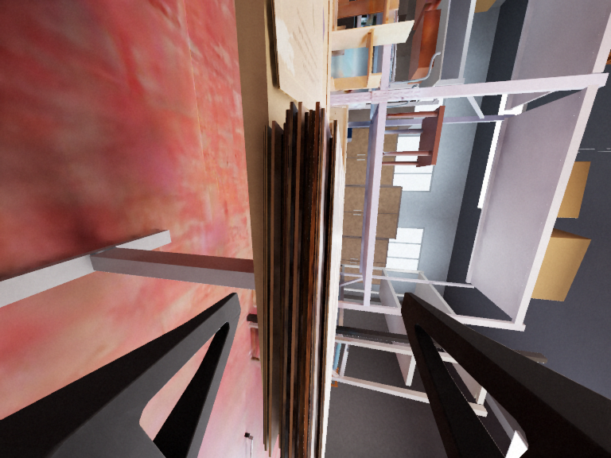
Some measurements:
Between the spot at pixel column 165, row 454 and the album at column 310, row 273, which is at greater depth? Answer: The album at column 310, row 273
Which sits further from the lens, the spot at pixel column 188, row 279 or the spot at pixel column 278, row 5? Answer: The spot at pixel column 188, row 279
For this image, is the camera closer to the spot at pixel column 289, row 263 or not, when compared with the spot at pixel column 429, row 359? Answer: No
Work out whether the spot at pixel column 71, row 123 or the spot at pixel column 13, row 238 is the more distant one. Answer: The spot at pixel column 71, row 123
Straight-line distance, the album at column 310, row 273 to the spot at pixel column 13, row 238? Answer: 83 centimeters
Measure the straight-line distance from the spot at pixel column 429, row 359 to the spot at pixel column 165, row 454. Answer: 11 centimeters
